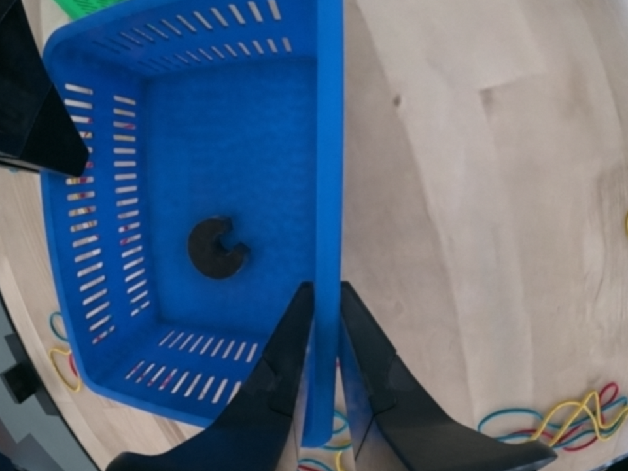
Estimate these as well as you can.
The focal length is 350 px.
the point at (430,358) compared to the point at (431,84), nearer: The point at (431,84).
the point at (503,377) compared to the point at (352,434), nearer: The point at (352,434).
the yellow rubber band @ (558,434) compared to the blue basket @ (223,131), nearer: The blue basket.
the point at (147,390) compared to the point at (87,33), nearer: The point at (87,33).
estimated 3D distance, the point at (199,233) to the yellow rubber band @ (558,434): 28.7 cm.
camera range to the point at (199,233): 14.1 cm.
